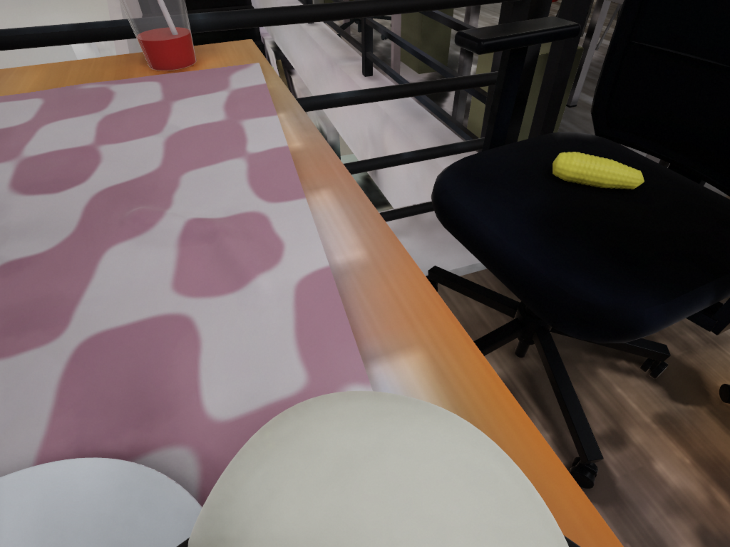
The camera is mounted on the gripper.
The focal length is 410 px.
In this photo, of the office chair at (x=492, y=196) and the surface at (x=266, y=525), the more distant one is the office chair at (x=492, y=196).
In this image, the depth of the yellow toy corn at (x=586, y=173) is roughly 76.2 centimeters.
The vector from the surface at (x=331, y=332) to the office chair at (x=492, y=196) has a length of 62.0 centimeters.
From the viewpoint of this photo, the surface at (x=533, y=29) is 78.2 centimeters away.
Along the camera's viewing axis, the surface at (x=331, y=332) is 24.2 centimeters out.
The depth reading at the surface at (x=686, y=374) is 108.4 centimeters.
